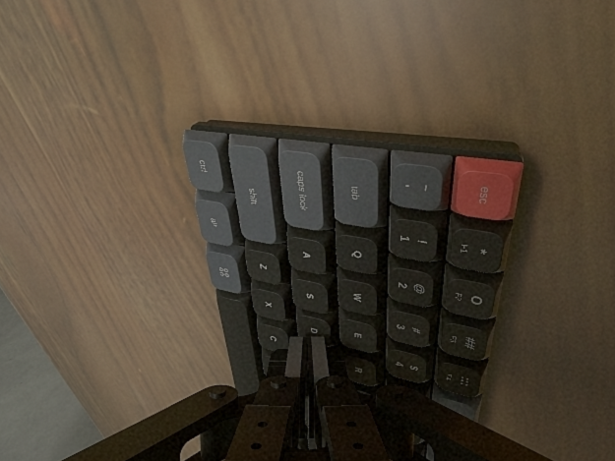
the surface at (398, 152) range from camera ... 0.148 m
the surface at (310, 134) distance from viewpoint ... 0.163 m
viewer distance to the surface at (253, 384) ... 0.235 m
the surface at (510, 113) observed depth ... 0.147 m
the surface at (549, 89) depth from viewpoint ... 0.139 m
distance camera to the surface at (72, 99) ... 0.209 m
